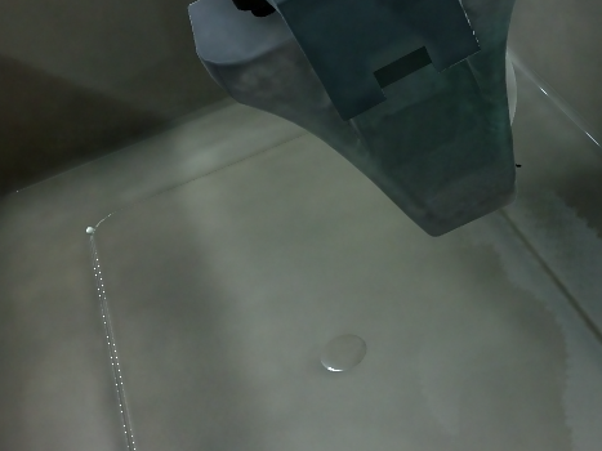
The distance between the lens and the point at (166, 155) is 30.7cm.
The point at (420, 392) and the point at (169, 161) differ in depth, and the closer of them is the point at (420, 392).
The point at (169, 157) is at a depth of 30.6cm.
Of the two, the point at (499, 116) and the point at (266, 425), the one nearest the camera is the point at (499, 116).
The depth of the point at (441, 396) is 20.8cm.
